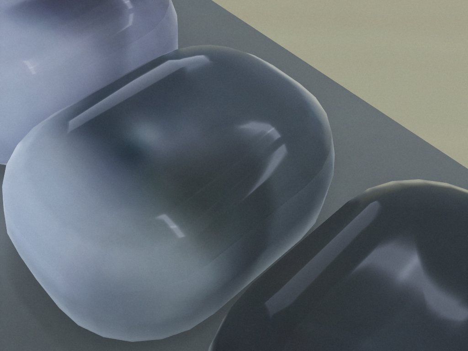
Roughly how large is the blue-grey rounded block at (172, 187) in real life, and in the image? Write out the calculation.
Physical size ~ 10.7 cm
Edges: (36, 278), (312, 94)
Size in pixels = sqrt((312 - 36)**2 + (278 - 94)**2) = 332 px
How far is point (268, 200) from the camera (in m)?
0.173
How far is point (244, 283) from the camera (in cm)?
18.8
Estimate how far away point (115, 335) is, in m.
0.176
